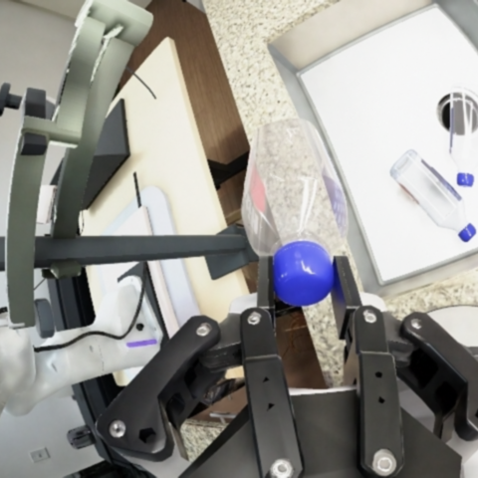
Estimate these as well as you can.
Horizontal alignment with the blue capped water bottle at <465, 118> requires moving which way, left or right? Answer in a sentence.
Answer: The blue capped water bottle at <465, 118> is positioned to the gripper's right.
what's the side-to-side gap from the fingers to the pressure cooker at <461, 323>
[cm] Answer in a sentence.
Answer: The lateral offset of the pressure cooker at <461, 323> from the gripper fingertips is 16.3 cm to the right.
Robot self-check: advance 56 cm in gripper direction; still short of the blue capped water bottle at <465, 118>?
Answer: no
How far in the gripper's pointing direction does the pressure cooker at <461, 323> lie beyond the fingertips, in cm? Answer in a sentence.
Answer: The approach depth from the fingertips to the pressure cooker at <461, 323> is about 3.5 cm.
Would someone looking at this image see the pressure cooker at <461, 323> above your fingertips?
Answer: No.
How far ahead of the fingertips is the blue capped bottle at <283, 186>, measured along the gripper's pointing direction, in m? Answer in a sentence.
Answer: The approach-axis offset between the TCP and the blue capped bottle at <283, 186> is 0.032 m.
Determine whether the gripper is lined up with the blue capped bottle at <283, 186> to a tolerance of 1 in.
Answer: no
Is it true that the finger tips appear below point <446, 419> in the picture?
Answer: No.
